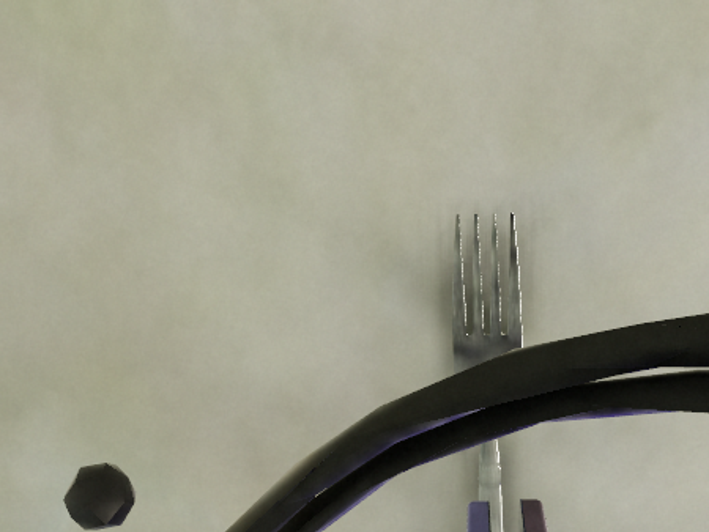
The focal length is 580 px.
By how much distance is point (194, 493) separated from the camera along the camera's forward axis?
0.234m

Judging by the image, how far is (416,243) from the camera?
0.210m

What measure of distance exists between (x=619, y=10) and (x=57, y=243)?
206 mm

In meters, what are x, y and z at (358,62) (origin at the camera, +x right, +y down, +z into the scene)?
(0.006, -0.062, 0.212)

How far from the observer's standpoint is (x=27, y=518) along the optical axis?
0.250m

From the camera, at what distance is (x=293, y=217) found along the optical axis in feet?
0.721

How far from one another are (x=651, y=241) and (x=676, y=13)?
70 mm

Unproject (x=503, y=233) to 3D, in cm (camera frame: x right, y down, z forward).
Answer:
(5.4, -1.0, 20.3)

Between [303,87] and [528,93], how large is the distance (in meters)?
0.074

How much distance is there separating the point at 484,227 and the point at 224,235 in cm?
9.1

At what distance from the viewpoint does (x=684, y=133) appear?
0.188 m

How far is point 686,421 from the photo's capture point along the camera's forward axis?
7.42 inches

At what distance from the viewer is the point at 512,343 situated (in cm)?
20.1

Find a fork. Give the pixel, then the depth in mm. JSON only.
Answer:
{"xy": [470, 354], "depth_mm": 205}

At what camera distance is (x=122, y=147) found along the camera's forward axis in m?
0.232
